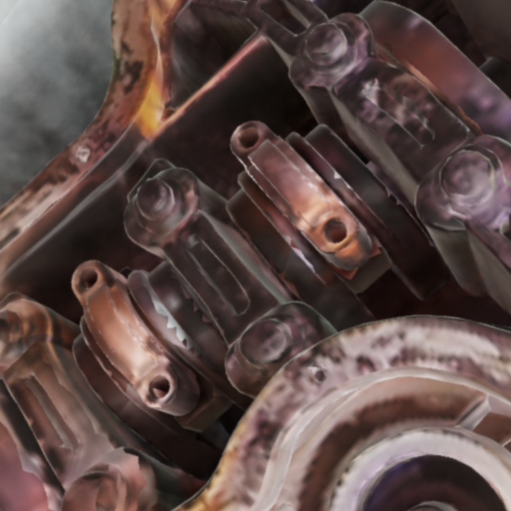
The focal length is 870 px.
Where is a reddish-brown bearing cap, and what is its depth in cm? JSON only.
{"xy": [268, 165], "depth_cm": 32.3}
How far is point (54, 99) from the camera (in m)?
0.54
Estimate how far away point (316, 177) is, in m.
0.32
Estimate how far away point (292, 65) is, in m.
0.34
